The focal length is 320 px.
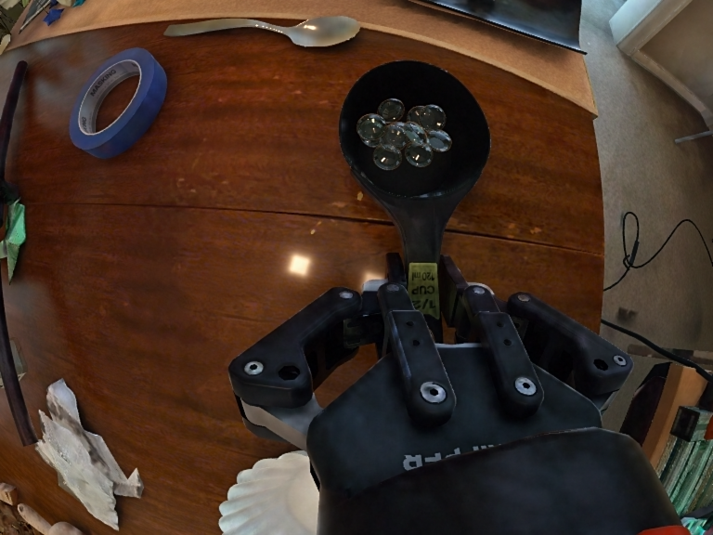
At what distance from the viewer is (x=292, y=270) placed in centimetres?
21.1

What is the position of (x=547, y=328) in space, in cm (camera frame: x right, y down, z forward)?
(7.2, 2.3, 10.5)

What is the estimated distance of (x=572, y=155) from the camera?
0.701 ft

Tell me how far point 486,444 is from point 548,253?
0.627 feet

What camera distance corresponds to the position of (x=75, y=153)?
0.221m

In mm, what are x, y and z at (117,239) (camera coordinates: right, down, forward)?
(-198, -23, 214)

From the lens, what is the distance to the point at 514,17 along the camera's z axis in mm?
209

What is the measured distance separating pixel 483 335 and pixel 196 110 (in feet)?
0.856

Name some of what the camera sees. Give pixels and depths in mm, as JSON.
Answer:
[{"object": "white crumpled paper", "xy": [82, 461], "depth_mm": 172}, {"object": "metal spoon", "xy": [299, 34], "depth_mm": 220}, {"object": "glass pebble", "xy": [421, 157], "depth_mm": 182}, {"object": "blue tape roll", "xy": [105, 144], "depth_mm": 197}, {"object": "green crumpled scrap", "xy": [18, 226], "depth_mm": 211}]

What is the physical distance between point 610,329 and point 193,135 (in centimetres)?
136.6

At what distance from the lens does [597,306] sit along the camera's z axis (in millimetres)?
206

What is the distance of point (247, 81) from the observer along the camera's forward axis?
22.1cm

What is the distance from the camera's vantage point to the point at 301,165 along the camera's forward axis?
0.215 m

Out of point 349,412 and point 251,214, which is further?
point 251,214

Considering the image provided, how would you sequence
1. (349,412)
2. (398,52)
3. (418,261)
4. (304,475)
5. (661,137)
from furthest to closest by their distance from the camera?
(661,137)
(398,52)
(304,475)
(418,261)
(349,412)

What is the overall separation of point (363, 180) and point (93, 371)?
0.278 metres

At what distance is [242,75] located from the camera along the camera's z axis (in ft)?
0.727
